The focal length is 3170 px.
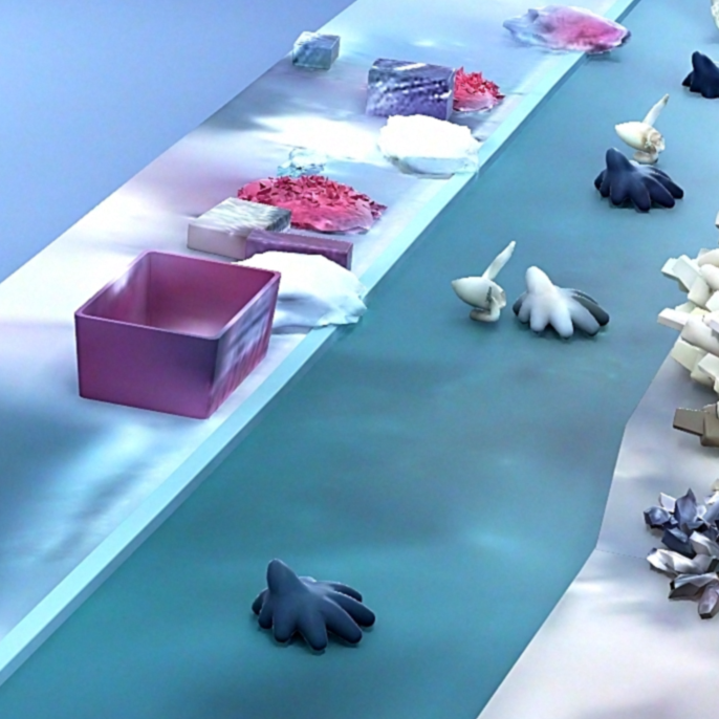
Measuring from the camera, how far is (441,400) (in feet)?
12.01

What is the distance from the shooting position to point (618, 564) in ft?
10.41

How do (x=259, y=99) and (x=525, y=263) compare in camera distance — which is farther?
(x=259, y=99)

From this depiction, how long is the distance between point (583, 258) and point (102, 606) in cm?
127.5

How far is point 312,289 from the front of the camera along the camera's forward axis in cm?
384.9

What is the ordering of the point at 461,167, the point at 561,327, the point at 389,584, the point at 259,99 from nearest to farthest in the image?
the point at 389,584, the point at 561,327, the point at 461,167, the point at 259,99

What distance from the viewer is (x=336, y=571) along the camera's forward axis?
3.20m

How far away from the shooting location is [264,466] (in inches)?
135.37

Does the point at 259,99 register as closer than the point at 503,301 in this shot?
No

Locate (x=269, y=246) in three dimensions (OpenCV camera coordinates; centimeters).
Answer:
(-11.2, -14.1, 397.2)

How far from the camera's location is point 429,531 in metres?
3.31

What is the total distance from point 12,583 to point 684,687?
0.67 m

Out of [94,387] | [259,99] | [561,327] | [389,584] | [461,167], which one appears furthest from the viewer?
[259,99]

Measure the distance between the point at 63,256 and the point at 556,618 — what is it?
1168mm

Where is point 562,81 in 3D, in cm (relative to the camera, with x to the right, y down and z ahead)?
(31.6, -43.4, 494.6)

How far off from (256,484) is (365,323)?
0.53 metres

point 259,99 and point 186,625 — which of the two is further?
point 259,99

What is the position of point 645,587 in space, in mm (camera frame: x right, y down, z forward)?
(282, 225, 3126)

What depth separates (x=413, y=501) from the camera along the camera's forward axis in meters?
3.38

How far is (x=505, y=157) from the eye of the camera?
4.56 m

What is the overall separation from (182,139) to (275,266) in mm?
652

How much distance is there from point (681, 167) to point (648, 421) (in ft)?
3.67

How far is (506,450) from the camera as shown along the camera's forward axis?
353.9 centimetres
